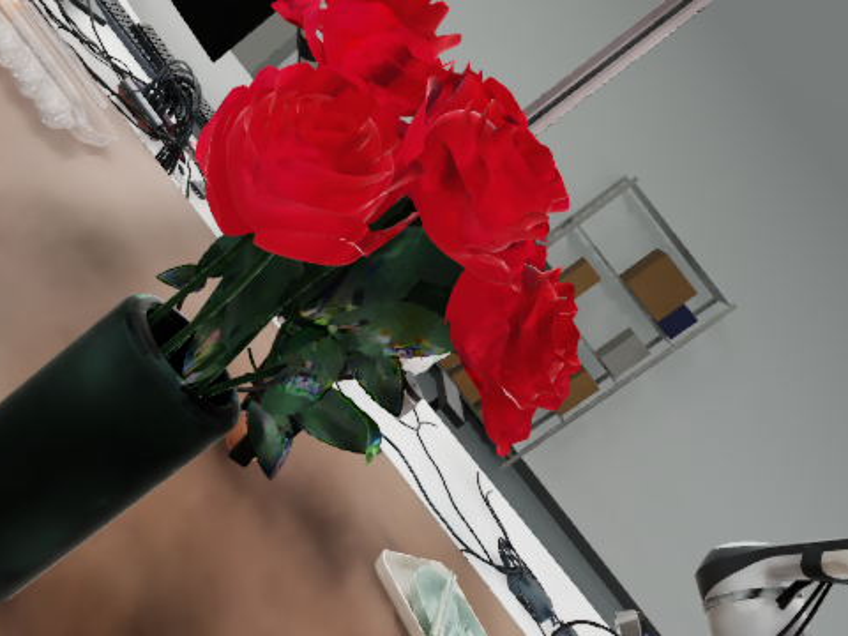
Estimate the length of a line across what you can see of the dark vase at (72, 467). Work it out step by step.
Physical span ≈ 9.2 cm
Endpoints: (14, 390), (113, 521)
Span in pixels = √((113 − 14)² + (521 − 390)²) = 164 px
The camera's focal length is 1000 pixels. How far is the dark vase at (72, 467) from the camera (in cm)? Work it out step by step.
Distance from the camera = focal length × physical span / span in pixels = 1000 × 9.2 / 164 = 56.1 cm
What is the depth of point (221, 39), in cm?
169.9
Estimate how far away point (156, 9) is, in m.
2.44
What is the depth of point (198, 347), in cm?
53.6
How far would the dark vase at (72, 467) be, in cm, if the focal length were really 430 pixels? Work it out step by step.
Distance from the camera = focal length × physical span / span in pixels = 430 × 9.2 / 164 = 24.1 cm
